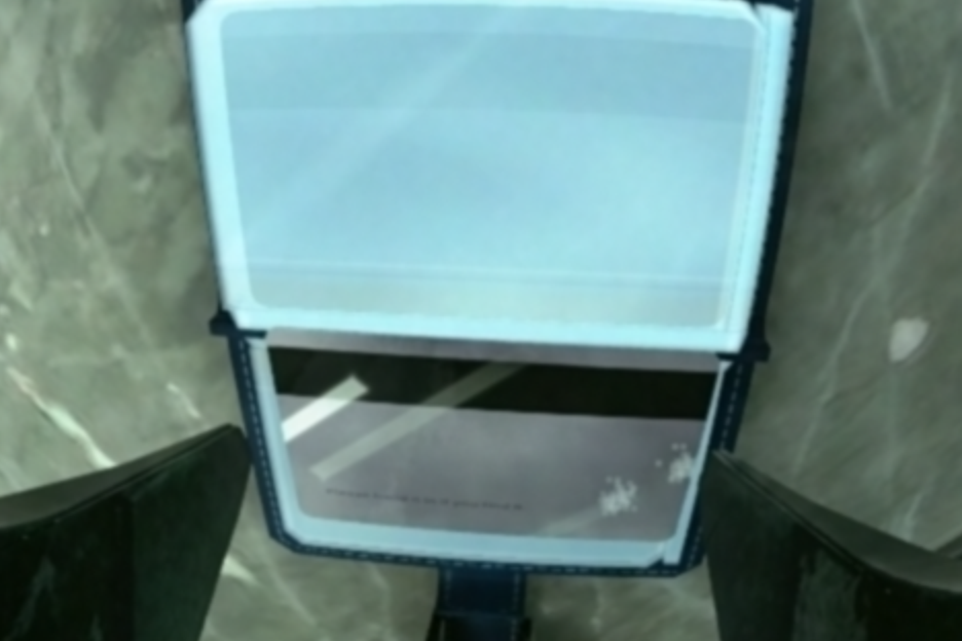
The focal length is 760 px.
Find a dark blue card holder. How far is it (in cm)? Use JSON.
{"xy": [658, 120], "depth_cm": 11.1}
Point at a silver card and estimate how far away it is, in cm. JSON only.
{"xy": [519, 467], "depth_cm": 15.2}
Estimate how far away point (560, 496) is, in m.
0.156
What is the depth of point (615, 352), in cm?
13.5
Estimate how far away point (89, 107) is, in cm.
13.4
